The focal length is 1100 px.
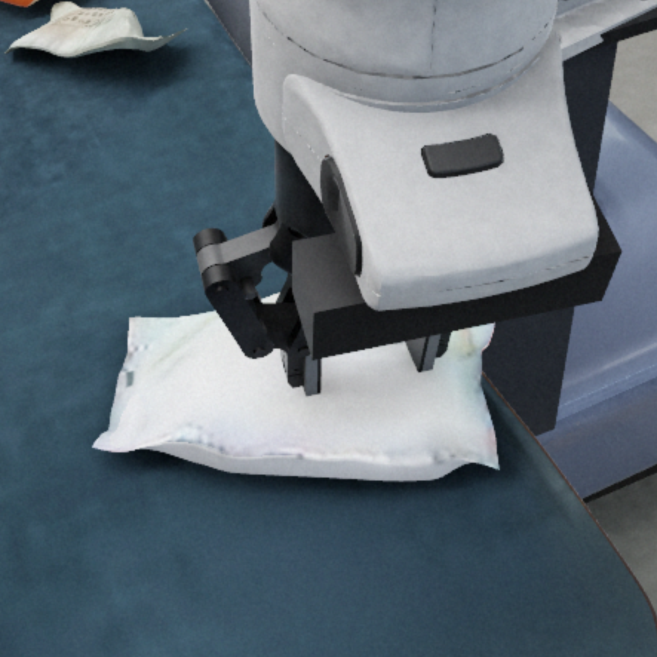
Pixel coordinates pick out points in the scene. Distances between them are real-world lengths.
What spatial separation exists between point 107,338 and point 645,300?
729mm

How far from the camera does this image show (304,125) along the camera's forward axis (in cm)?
30.2

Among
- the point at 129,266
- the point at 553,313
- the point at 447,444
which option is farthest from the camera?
the point at 553,313

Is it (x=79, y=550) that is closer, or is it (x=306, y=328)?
(x=306, y=328)

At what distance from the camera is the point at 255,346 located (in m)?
0.431

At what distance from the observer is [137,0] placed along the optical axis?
74.6 cm

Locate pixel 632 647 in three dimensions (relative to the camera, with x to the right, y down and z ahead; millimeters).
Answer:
(115, 121, 427)

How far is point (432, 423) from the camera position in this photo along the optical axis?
468 millimetres

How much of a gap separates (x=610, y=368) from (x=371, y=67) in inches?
33.31

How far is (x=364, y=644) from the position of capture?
43.3 cm

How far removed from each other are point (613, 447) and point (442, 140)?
89.5 centimetres

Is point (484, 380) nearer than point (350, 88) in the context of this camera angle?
No

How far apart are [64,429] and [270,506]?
0.348 feet

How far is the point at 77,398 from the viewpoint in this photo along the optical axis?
0.519 m

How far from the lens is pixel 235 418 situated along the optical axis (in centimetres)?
47.2

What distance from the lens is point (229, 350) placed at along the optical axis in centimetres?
49.9

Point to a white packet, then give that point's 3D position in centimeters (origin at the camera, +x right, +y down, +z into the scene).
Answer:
[122, 33], at (-12.2, -17.4, 64.2)

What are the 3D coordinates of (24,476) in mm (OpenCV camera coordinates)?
(-135, 66, 491)
